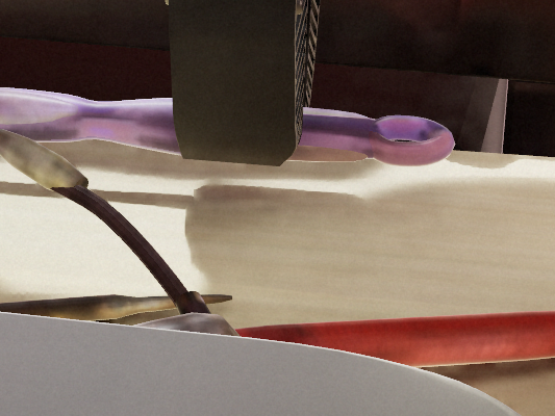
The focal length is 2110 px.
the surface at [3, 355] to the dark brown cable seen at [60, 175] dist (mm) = 130
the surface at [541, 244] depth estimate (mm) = 463
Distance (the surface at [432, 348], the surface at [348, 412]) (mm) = 113
